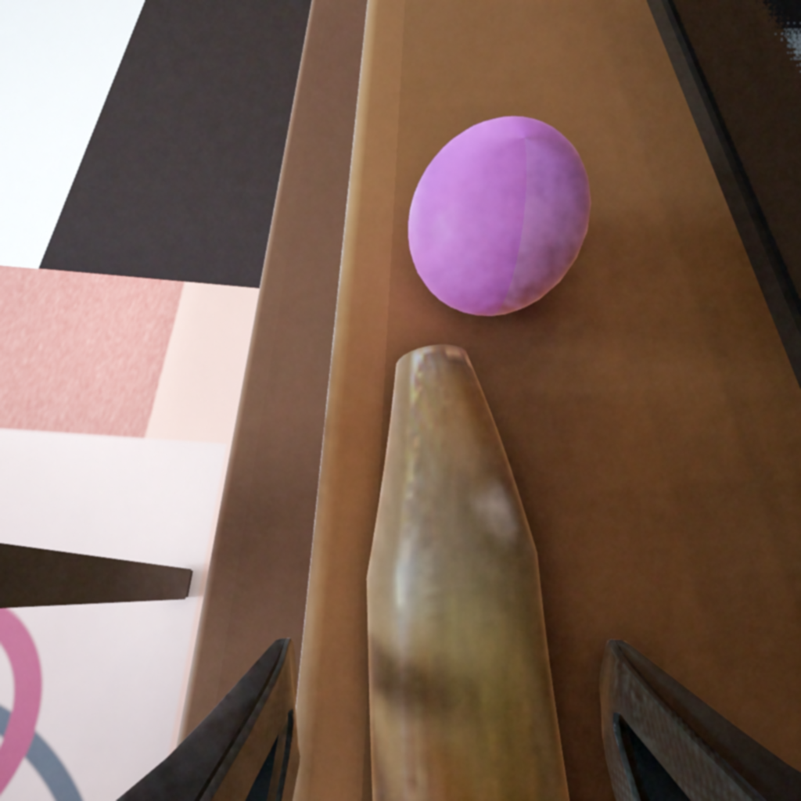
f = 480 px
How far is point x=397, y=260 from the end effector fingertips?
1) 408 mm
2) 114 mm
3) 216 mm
2
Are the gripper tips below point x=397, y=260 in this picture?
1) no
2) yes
2
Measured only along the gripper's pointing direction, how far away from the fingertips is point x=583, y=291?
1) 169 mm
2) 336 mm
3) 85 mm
3
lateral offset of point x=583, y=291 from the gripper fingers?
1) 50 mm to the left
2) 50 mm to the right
2
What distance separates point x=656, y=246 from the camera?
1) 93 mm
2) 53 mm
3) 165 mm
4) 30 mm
3
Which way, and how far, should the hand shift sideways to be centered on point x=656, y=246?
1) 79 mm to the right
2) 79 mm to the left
1
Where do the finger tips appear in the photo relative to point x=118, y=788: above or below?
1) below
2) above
2
